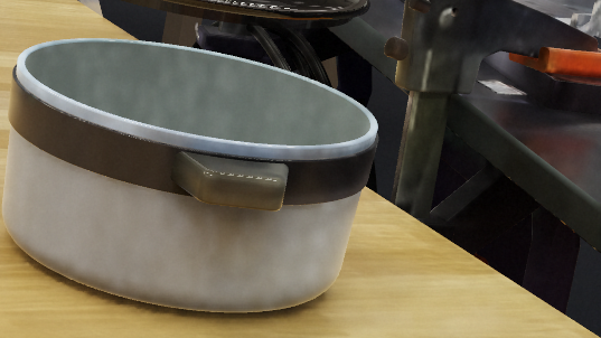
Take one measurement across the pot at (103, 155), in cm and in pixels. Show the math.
Physical span ≈ 11.7 cm
Opposite edges: (7, 146), (356, 209)
Span in the image = √((356 - 7)² + (209 - 146)²) = 355 px
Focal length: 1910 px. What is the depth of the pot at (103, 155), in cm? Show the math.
Distance from the camera = focal length × physical span / span in the image = 1910 × 11.7 / 355 = 62.9 cm
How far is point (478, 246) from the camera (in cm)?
84.8
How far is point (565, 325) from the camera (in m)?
0.69
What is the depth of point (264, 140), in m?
0.71
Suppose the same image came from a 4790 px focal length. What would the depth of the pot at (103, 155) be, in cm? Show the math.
Distance from the camera = focal length × physical span / span in the image = 4790 × 11.7 / 355 = 157.9 cm
